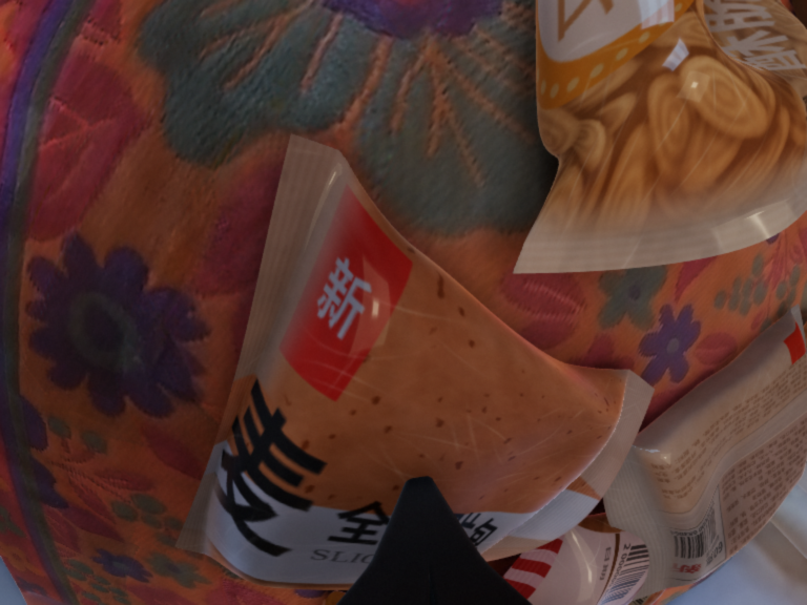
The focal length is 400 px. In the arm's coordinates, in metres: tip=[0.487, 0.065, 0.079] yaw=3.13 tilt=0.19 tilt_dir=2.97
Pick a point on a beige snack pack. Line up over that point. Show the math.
Beige snack pack: at (707, 440)
Going straight down, the gripper lands at: (394, 410)
Error right in the image ≈ 0.119 m
Error up in the image ≈ -0.027 m
Image right, in the arm's axes = (cos(yaw), sin(yaw)) = (cos(3.13), sin(3.13)) = (-1.000, 0.012)
Image up, in the arm's axes = (-sin(yaw), cos(yaw)) = (-0.012, -1.000)
Move = error right × image right + error up × image up = 0.119 × (-1.000, 0.012) + (-0.027) × (-0.012, -1.000) = (-0.119, 0.028) m
New position = tip + move = (0.487, 0.065) + (-0.119, 0.028) = (0.368, 0.093) m
Distance to move = √((-0.119)² + 0.028²) = 0.122 m
Already lined up (within 0.02 m)? 0.122 ≥ 0.02, so no
